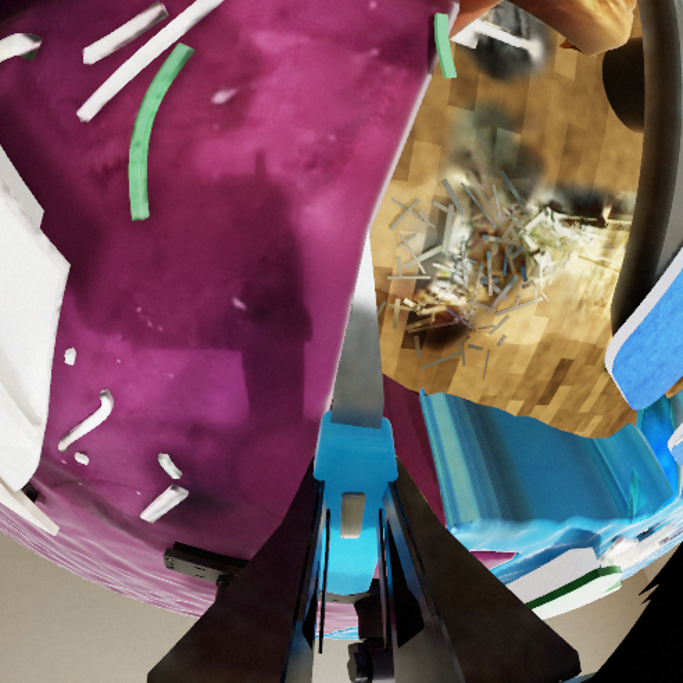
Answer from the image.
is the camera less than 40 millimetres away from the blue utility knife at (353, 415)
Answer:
No
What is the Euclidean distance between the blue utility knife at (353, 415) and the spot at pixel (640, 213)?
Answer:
Roughly 257 millimetres
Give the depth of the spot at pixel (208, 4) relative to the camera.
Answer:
Roughly 69 millimetres
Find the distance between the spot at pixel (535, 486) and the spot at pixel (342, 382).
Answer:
Roughly 398 millimetres
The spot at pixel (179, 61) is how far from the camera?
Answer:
Roughly 81 millimetres
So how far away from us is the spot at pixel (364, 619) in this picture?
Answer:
Roughly 326 millimetres
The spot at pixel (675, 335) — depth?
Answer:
Roughly 174 millimetres
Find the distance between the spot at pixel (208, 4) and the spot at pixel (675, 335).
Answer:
Roughly 340 millimetres
